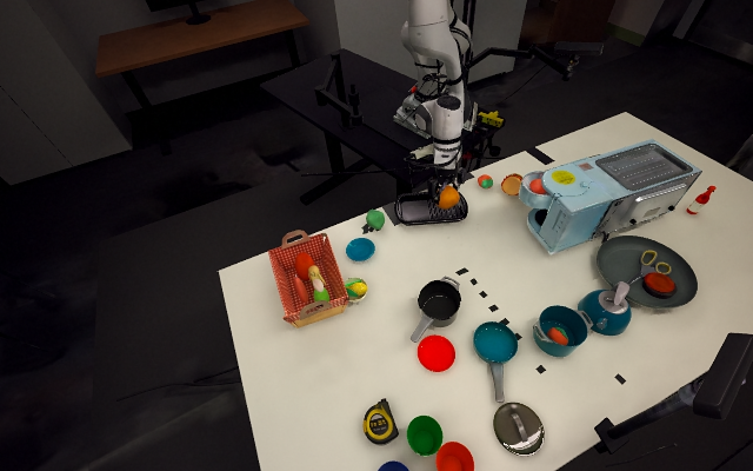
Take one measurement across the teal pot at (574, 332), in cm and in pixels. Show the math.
Physical size ≈ 13.7 cm
Edge pixels: (541, 348), (578, 310)
Size in pixels = √((578 − 541)² + (348 − 310)²) = 53 px
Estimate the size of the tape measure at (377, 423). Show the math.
Physical size ≈ 7.4 cm
Edge pixels: (363, 429), (394, 418)
Size in pixels = √((394 − 363)² + (429 − 418)²) = 33 px
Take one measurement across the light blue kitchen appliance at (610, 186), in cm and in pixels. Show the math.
Physical size ≈ 24.3 cm
Edge pixels: (600, 154), (624, 228)
Size in pixels = √((624 − 600)² + (228 − 154)²) = 78 px
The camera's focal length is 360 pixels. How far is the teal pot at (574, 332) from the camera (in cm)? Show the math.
Distance from the camera = focal length × physical size ÷ size in pixels = 360 × 13.7 ÷ 53 = 93.1 cm
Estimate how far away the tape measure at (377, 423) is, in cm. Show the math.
Distance from the camera = focal length × physical size ÷ size in pixels = 360 × 7.4 ÷ 33 = 80.7 cm
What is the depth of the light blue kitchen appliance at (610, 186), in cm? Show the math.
Distance from the camera = focal length × physical size ÷ size in pixels = 360 × 24.3 ÷ 78 = 112.2 cm
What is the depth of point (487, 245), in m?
1.181
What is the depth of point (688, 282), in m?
1.025
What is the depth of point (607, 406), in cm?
85.0
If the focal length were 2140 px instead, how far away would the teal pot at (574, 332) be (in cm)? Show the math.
Distance from the camera = focal length × physical size ÷ size in pixels = 2140 × 13.7 ÷ 53 = 553.2 cm
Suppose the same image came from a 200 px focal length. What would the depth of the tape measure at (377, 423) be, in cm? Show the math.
Distance from the camera = focal length × physical size ÷ size in pixels = 200 × 7.4 ÷ 33 = 44.8 cm
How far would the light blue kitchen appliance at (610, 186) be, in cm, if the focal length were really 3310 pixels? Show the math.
Distance from the camera = focal length × physical size ÷ size in pixels = 3310 × 24.3 ÷ 78 = 1031.2 cm
